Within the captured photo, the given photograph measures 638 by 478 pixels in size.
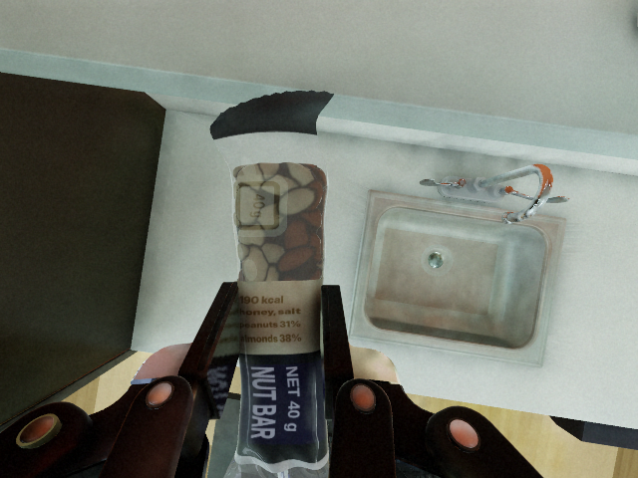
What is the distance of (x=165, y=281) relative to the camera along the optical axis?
64.8 cm

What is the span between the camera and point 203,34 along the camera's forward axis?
13.0 centimetres

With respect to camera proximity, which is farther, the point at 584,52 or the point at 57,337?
the point at 57,337

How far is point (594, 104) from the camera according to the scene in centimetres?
12.8

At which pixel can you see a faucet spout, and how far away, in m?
[542, 169], 0.411 m

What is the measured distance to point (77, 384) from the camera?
20.03 inches

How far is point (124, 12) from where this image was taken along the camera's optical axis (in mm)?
130

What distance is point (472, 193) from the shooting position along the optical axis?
0.615m

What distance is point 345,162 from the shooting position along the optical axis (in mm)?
639

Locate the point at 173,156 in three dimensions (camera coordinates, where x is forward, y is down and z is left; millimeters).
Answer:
(644, -202, 356)

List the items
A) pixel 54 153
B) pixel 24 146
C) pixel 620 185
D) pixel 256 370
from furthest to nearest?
pixel 620 185 → pixel 54 153 → pixel 24 146 → pixel 256 370

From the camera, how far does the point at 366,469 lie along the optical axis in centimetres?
4.6

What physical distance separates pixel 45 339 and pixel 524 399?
1002mm

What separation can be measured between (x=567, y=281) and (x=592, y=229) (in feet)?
0.453

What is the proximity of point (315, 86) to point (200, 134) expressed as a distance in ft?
2.022

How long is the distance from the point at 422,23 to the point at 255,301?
6.01 inches

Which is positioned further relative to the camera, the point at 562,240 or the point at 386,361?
the point at 562,240

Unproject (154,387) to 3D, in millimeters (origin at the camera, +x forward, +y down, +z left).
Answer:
(58, 33, 36)
